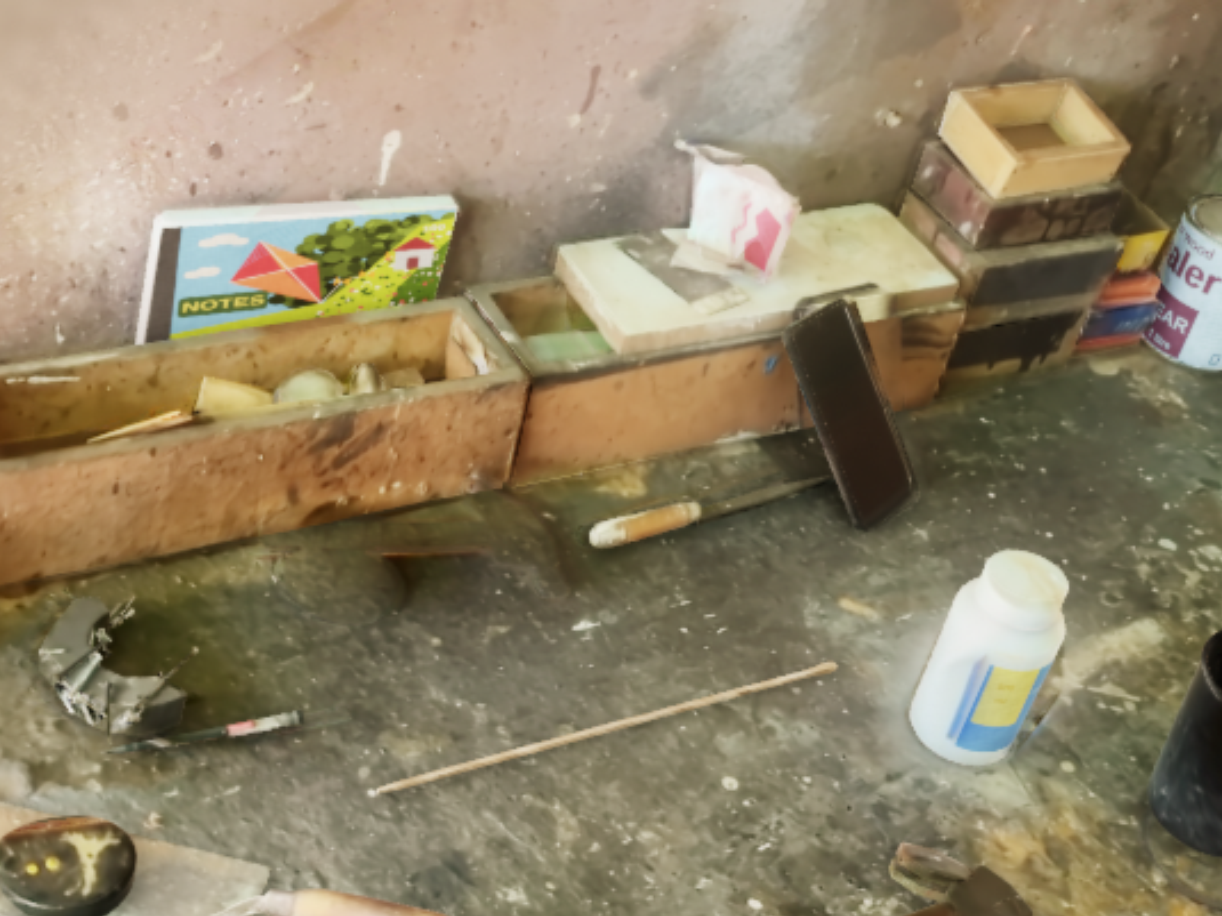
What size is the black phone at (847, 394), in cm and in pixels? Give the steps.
Physical size ≈ 17.4 cm
Edge pixels: (815, 310), (894, 518)
Size in the image = √((894 - 815)² + (518 - 310)²) = 222 px
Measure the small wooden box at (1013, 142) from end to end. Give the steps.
Physical size ≈ 13.5 cm
Edge pixels: (952, 149), (1121, 130)
Size in the image = √((1121 - 952)² + (149 - 130)²) = 170 px
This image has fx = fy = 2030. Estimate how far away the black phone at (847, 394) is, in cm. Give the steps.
Distance = focal length · physical size / size in the image = 2030 · 17.4 / 222 = 159.1 cm
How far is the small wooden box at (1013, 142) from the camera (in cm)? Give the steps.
Distance = focal length · physical size / size in the image = 2030 · 13.5 / 170 = 161.2 cm
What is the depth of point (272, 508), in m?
1.418
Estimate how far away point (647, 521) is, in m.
1.486
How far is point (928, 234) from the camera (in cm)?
165.6
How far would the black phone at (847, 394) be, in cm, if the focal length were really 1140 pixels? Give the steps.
Distance = focal length · physical size / size in the image = 1140 · 17.4 / 222 = 89.4 cm
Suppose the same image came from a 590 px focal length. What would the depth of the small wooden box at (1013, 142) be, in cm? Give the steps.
Distance = focal length · physical size / size in the image = 590 · 13.5 / 170 = 46.9 cm
